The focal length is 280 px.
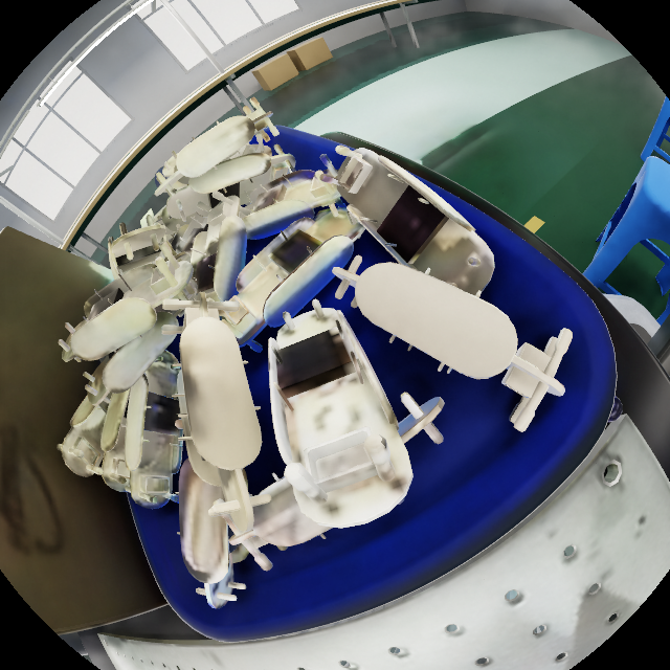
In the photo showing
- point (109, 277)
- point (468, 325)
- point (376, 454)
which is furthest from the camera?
point (109, 277)

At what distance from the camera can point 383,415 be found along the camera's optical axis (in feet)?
0.23

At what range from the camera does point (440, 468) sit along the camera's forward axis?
0.09 metres

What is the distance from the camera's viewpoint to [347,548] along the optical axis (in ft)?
0.28

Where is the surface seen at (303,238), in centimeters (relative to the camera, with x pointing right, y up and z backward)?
(-1.5, 4.7, -13.0)

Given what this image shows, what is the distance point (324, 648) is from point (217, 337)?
13.8 cm

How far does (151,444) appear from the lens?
123mm

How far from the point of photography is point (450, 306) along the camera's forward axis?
7.5 centimetres

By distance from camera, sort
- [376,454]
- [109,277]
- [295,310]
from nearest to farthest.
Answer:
[376,454], [295,310], [109,277]

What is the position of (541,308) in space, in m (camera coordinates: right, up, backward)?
(0.075, 0.010, -0.083)

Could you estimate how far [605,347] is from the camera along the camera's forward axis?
0.206 ft

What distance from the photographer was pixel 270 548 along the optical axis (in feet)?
0.32

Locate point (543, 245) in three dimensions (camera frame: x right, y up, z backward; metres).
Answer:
(0.097, 0.042, -0.102)

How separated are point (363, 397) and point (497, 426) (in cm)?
5.2

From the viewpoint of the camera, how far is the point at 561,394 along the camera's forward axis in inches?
2.40

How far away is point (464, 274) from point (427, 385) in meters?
0.04

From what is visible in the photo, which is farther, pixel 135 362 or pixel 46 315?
pixel 46 315

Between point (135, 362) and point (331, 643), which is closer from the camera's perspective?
point (331, 643)

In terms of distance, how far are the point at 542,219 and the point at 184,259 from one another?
3.768 feet

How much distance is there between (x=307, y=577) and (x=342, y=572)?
1.8 cm

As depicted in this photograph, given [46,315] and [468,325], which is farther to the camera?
[46,315]

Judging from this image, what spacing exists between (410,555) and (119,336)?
0.481 ft

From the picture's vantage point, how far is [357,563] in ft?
0.25
